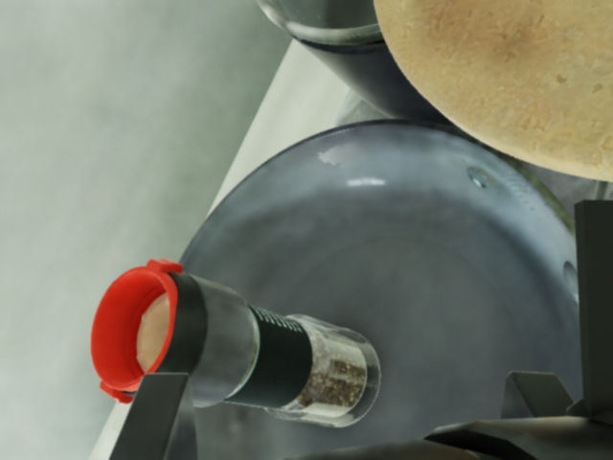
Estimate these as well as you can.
[request] What's the distance to pixel <179, 270> from the camera position?
[reply] Estimated at 18.6 cm.
[request] Looking at this photo, what's the depth of the pepper grinder at <184, 323>?
[reply] Close to 17.2 cm.
[request] Between pixel <502, 36> and pixel <80, 454>, which is at greater depth?
[reply] Pixel <80, 454> is the farther one.
[request] Pixel <41, 340> and pixel <451, 399>: which one is nearer to the camera?
[reply] I'd say pixel <451, 399>.
[request] In this photo, does pixel <403, 199> lie less than 10 cm from the point the shot was taken from? (Y/N)
[reply] N.
[request] How far does the camera sit from pixel <275, 116>?
[reply] I'd say 39.3 cm.
[request] How far from pixel <275, 116> is the pepper grinder at <184, 323>?
[reply] About 24.3 cm.
